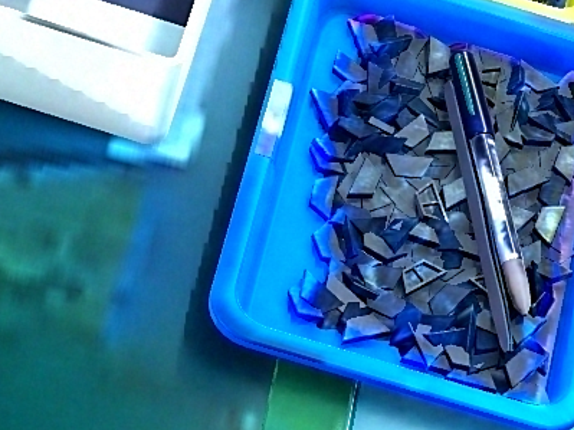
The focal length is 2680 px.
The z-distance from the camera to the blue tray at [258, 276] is 4.1ft.
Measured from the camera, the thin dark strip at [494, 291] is 4.1ft away.
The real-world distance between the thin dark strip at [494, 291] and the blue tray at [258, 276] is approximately 0.4ft.
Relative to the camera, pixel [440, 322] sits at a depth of 4.1ft.
